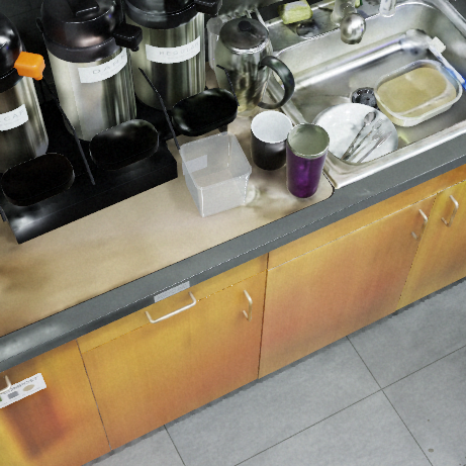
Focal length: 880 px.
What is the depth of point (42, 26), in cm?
160.9
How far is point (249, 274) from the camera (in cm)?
191.0
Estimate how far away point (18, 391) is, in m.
1.80
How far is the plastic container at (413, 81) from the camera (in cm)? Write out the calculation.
Physical size: about 21.1 cm
Opposite edges: (379, 109), (453, 74)
Apparent size = sqrt((453 - 379)^2 + (109 - 74)^2) = 82 px
Distance = focal length * physical size / apparent size = 880 * 21.1 / 82 = 226.4 cm
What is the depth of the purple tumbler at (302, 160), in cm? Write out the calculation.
Physical size: about 7.8 cm
Opposite edges: (286, 160), (325, 160)
Apparent size = 325 - 286 = 39 px
Distance = focal length * physical size / apparent size = 880 * 7.8 / 39 = 176.0 cm
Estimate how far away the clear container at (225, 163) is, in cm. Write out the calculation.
Physical size: about 15.4 cm
Opposite edges: (206, 137), (229, 209)
Apparent size = sqrt((229 - 206)^2 + (209 - 137)^2) = 76 px
Distance = focal length * physical size / apparent size = 880 * 15.4 / 76 = 178.3 cm
